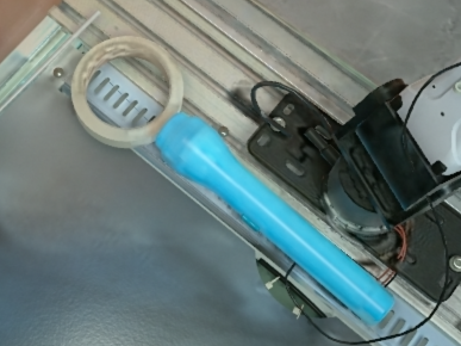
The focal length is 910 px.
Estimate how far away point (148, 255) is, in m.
0.75
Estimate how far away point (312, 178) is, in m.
0.76
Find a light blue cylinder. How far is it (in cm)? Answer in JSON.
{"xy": [197, 143], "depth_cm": 74.0}
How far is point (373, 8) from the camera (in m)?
0.84
